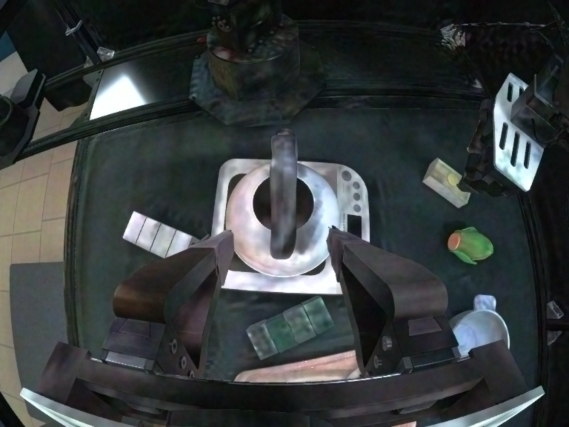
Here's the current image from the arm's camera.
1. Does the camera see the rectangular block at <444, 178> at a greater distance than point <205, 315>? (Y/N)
Y
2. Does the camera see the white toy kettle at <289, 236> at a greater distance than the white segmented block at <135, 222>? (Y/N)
N
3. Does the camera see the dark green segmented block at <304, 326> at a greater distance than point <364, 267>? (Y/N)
Y
